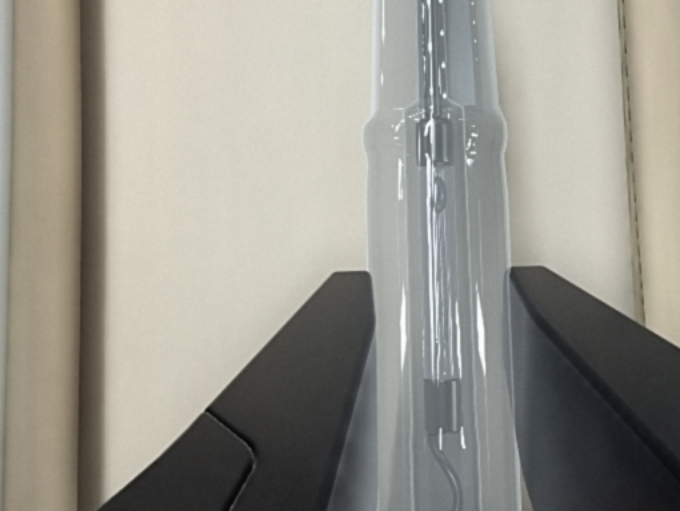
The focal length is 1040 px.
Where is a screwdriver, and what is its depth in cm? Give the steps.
Location: (443, 116)
Edge pixels: (370, 112), (501, 109)
Apparent size = √((501 - 370)² + (112 - 109)²) = 131 px
Real size ≈ 1.3 cm
Distance = focal length · real size / apparent size = 1040 · 1.3 / 131 = 10.3 cm
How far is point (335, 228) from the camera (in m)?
0.142
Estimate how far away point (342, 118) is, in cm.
14.4
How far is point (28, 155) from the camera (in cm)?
12.3
